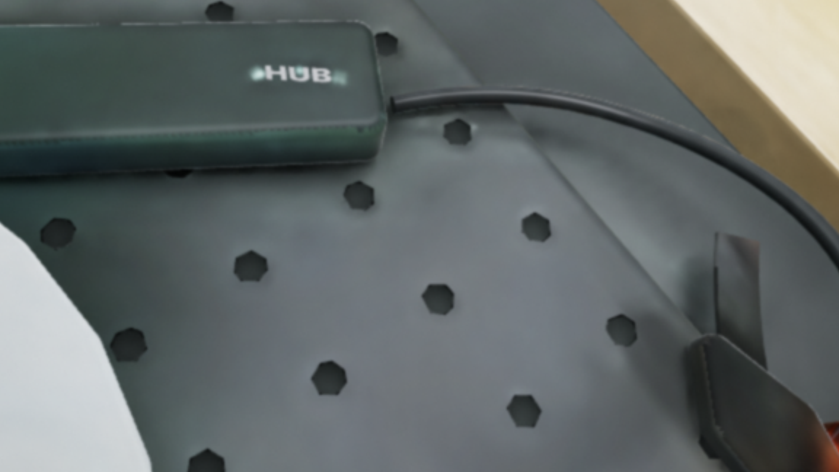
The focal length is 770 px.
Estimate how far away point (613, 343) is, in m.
0.147
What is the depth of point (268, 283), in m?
0.144
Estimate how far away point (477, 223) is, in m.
0.154
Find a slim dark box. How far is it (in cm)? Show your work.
Location: (63, 85)
Opposite edges: (148, 23), (151, 170)
Size in the image = sqrt((151 - 148)^2 + (170 - 23)^2) = 147 px
True size ≈ 2.8 cm
Depth = focal length * true size / size in the image = 770 * 2.8 / 147 = 14.7 cm
